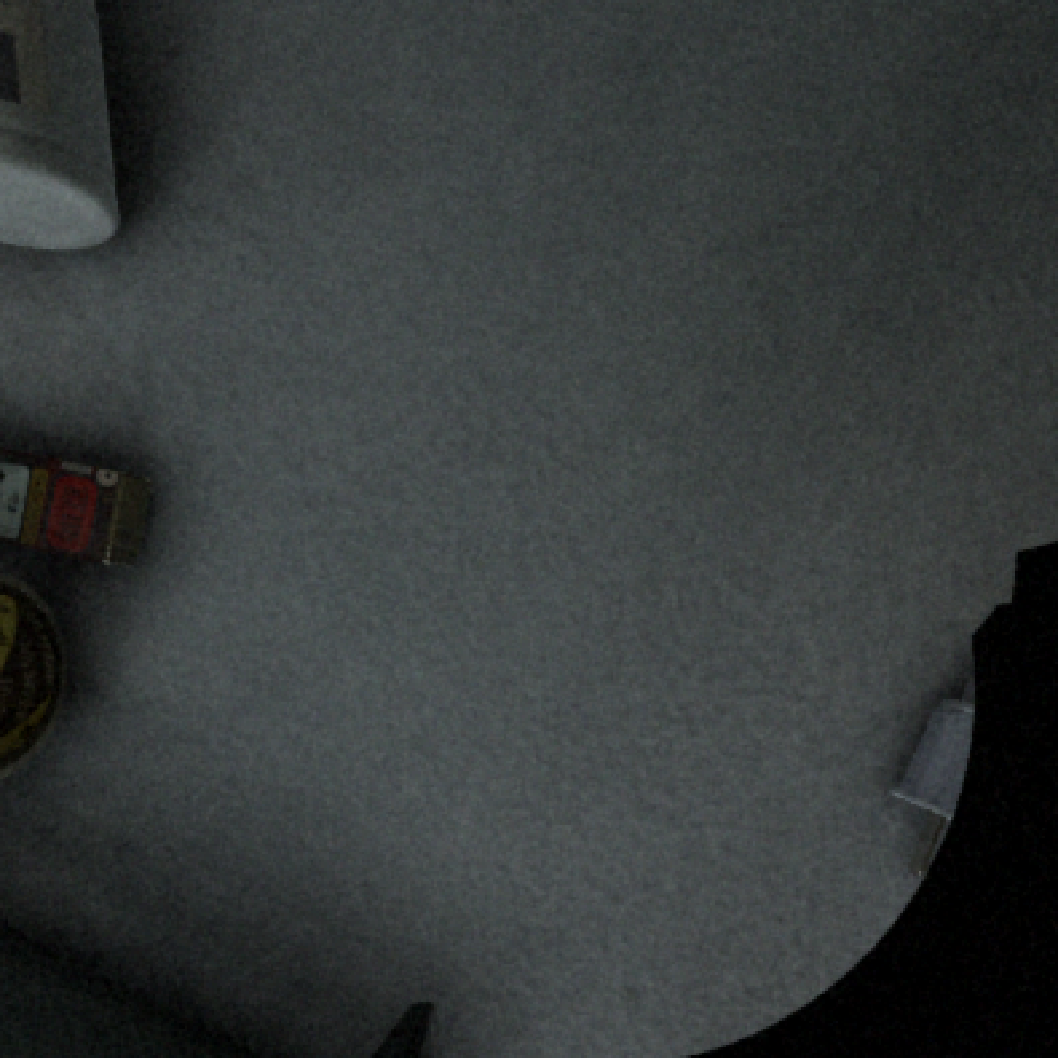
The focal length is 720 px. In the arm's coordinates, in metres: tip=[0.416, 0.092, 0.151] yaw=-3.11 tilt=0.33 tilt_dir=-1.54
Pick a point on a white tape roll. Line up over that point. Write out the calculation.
White tape roll: pixel (9, 719)
Going straight down, the gripper lands at: (621, 832)
Offset right in the picture ≈ -0.157 m
Offset up in the picture ≈ 0.032 m
Picture right, in the arm's axes = (cos(yaw), sin(yaw)) = (cos(-3.11), sin(-3.11)) = (-1.000, -0.032)
Picture up, in the arm's axes = (-sin(yaw), cos(yaw)) = (0.032, -1.000)
Move = offset right · picture right + offset up · picture up = -0.157 · (-1.000, -0.032) + 0.032 · (0.032, -1.000) = (0.158, -0.027) m
New position = tip + move = (0.416, 0.092) + (0.158, -0.027) = (0.574, 0.065) m
Length of the move = √(0.158² + (-0.027)²) = 0.160 m
Lined up to begin with (within 0.02 m)? 0.160 ≥ 0.02, so no
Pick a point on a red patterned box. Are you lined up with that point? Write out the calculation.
Red patterned box: pixel (81, 526)
Going straight down, the gripper lands at: (621, 832)
Offset right in the picture ≈ -0.136 m
Offset up in the picture ≈ 0.081 m
Picture right, in the arm's axes = (cos(yaw), sin(yaw)) = (cos(-3.11), sin(-3.11)) = (-1.000, -0.032)
Picture up, in the arm's axes = (-sin(yaw), cos(yaw)) = (0.032, -1.000)
Move = offset right · picture right + offset up · picture up = -0.136 · (-1.000, -0.032) + 0.081 · (0.032, -1.000) = (0.139, -0.077) m
New position = tip + move = (0.416, 0.092) + (0.139, -0.077) = (0.555, 0.015) m
Length of the move = √(0.139² + (-0.077)²) = 0.159 m
Lined up (within 0.02 m)? 0.159 ≥ 0.02, so no
